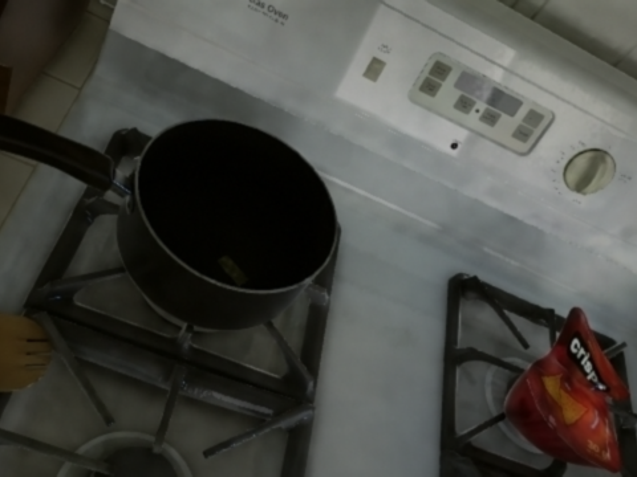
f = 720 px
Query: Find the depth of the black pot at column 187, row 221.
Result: about 68.6 cm
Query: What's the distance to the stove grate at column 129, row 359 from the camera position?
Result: about 60.9 cm
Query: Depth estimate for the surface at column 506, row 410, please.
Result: about 71.9 cm
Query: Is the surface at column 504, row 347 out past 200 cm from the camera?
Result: no
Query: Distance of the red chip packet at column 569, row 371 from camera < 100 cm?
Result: yes
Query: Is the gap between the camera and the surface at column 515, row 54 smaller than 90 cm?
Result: yes
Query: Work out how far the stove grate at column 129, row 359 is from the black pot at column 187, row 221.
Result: about 14.5 cm
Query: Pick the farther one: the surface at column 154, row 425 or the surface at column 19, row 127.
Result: the surface at column 154, row 425
